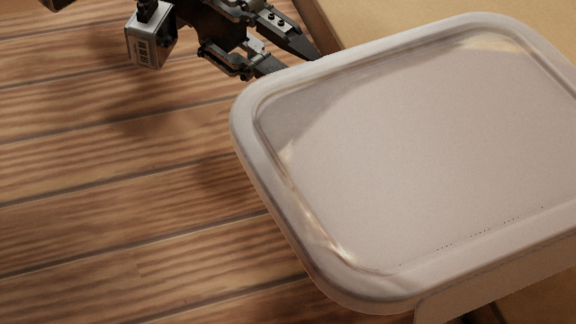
Camera-to-spot at <447, 97> range in millimetres? Use a full sentence. The photo places the spot at <447, 97> at a depth of 535 mm.
For this image, determine the depth of the spot at <527, 276>. [millimetres] Use a full sentence. The range from the camera to the spot at <527, 276> is 467 mm.
Can you see whether the spot at <165, 181> or the spot at <349, 13> is farther from the camera? Use a full sentence. Of the spot at <165, 181> and the spot at <349, 13>, the one with the larger depth is the spot at <349, 13>.
Estimate how far from the lens the spot at <52, 33> is. [millimetres] Use a full sentence. The range from the camera to the spot at <52, 33> is 751 mm.
